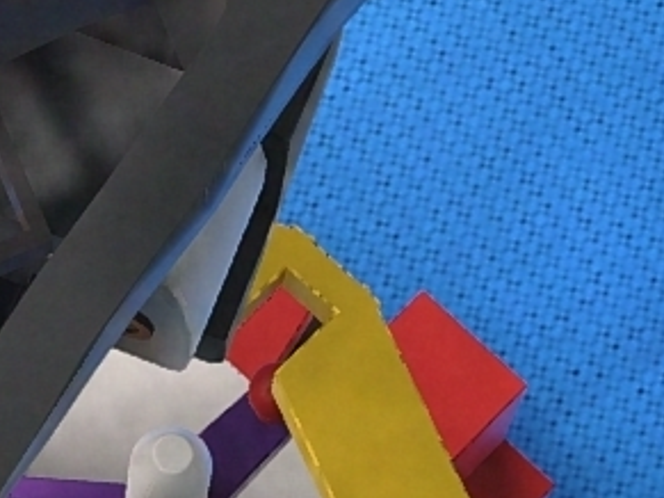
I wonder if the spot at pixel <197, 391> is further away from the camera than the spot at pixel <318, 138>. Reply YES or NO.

NO

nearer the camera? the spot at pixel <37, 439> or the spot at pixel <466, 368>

the spot at pixel <37, 439>

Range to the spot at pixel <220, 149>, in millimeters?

217mm

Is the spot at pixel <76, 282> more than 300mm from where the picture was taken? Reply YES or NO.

NO

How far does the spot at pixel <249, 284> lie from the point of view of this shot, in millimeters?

257mm

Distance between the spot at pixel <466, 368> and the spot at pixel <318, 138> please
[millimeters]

60mm

